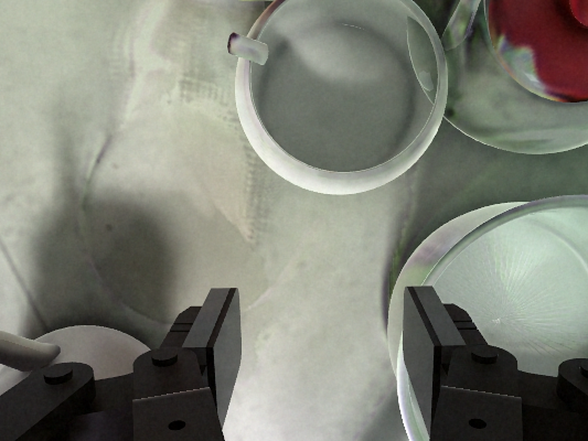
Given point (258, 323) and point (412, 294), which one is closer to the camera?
point (412, 294)

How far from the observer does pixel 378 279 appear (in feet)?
1.164

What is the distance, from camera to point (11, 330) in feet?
1.186

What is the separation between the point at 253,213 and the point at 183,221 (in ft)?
0.137

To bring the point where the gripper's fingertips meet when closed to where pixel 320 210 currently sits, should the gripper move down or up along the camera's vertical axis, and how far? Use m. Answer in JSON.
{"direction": "up", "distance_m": 0.034}

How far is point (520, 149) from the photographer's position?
0.994 feet

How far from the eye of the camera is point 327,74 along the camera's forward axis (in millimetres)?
342

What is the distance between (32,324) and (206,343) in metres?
0.278

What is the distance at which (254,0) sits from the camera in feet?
1.124

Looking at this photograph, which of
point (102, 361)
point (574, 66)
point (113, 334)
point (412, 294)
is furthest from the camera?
point (113, 334)

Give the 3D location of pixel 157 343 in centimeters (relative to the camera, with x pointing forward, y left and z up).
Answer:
(36.0, 8.3, -7.4)

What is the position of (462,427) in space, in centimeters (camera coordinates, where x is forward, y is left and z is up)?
(8.3, -2.4, -2.9)

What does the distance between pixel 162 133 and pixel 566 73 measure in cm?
21.8

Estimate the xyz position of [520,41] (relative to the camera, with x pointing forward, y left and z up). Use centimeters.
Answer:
(25.8, -9.9, 7.9)

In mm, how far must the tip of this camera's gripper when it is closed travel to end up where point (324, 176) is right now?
130

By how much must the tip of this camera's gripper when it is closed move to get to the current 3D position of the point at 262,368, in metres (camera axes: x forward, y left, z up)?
(0.205, 0.027, -0.062)

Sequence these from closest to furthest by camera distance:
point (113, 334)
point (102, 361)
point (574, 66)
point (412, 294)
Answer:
point (412, 294)
point (574, 66)
point (102, 361)
point (113, 334)

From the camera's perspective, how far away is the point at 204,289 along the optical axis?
0.357m

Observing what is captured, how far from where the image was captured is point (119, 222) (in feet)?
1.167

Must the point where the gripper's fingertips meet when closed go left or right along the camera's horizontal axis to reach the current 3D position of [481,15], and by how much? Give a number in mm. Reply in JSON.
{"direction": "right", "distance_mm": 77}

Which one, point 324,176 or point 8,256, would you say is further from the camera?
point 8,256

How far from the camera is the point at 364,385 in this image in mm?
359

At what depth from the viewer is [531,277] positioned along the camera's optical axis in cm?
35.0

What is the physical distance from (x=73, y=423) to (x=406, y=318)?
8.4cm

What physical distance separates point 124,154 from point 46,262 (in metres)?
0.080

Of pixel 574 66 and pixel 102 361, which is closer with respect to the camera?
pixel 574 66

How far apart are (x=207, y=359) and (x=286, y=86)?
0.245 m
